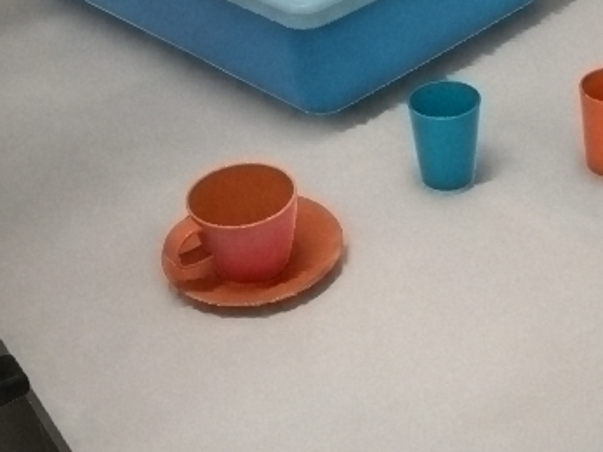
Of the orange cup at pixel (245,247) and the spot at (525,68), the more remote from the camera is the spot at (525,68).
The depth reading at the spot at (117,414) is 584 mm.
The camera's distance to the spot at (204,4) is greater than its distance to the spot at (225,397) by 205 mm.
